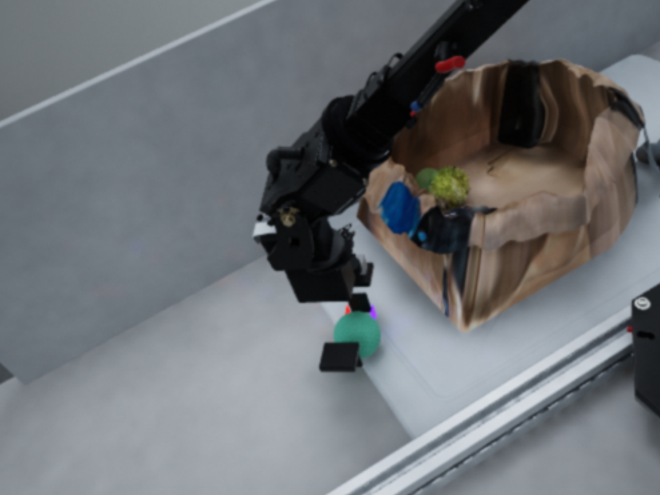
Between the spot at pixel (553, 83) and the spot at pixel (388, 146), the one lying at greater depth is the spot at pixel (553, 83).
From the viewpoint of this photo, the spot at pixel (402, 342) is 21.9 inches away.
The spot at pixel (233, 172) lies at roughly 24.6 inches from the camera.
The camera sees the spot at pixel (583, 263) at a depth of 22.3 inches.
